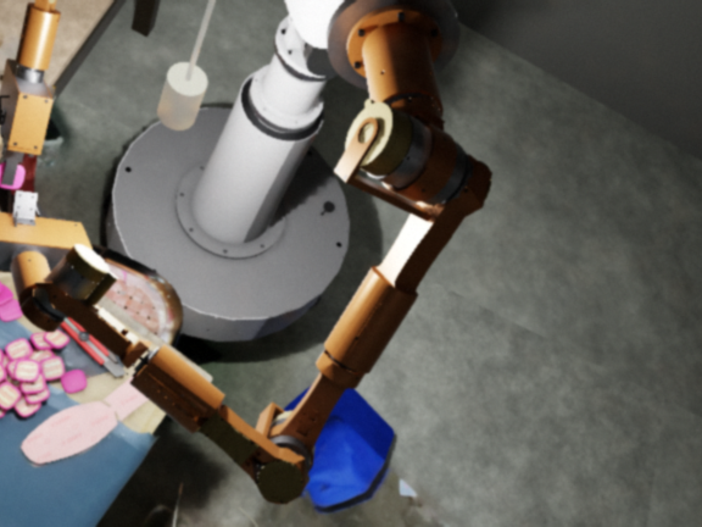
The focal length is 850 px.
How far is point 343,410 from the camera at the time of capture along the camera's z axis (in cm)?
212.1

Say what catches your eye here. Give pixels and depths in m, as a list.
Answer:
- pale pink insole (62, 438): 1.460 m

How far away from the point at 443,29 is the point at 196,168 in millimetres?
1001

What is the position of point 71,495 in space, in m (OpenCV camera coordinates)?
(-0.466, 0.387, 1.433)

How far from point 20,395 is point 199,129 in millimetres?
788

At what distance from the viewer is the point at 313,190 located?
6.662 feet

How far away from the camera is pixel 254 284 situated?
6.152 feet

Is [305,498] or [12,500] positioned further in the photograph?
[305,498]

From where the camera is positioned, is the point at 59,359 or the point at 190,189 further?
the point at 190,189

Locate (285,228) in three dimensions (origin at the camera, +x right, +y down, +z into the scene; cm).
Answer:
(-15.0, -8.0, 196.1)

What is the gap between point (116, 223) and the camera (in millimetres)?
1822

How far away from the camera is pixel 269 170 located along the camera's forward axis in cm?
163.0

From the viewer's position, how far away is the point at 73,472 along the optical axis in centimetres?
144.8

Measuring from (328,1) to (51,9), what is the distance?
15.38 inches

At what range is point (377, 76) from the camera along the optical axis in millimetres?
989

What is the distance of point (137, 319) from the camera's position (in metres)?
1.65

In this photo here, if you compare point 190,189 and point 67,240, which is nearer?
point 67,240

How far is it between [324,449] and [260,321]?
1.267ft
